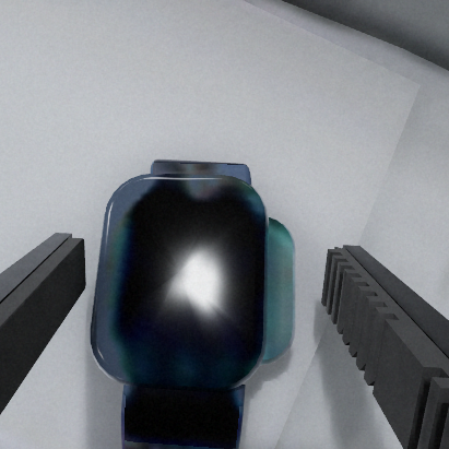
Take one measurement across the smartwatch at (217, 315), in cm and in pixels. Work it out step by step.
Real size ≈ 4.4 cm
Edges: (90, 315), (295, 315)
Apparent size = 295 - 90 = 205 px
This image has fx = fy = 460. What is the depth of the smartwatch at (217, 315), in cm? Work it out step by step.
Depth = focal length × real size / apparent size = 460 × 4.4 / 205 = 9.9 cm
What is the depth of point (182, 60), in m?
0.14
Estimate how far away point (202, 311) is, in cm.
9.5
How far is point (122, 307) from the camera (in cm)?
9.7
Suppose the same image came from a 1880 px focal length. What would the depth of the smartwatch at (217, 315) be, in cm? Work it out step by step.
Depth = focal length × real size / apparent size = 1880 × 4.4 / 205 = 40.4 cm
